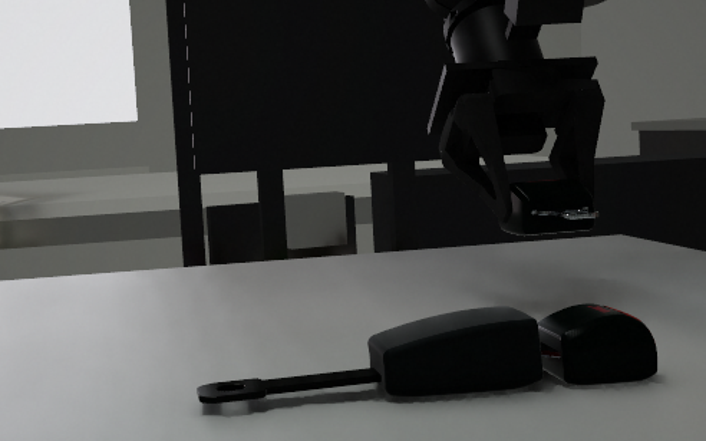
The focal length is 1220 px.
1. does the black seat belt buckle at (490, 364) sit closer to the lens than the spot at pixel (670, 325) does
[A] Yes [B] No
A
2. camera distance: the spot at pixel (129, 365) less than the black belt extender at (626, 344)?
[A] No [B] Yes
A
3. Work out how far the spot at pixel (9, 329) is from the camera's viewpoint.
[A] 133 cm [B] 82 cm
B
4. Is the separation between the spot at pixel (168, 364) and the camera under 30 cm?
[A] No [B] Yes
A
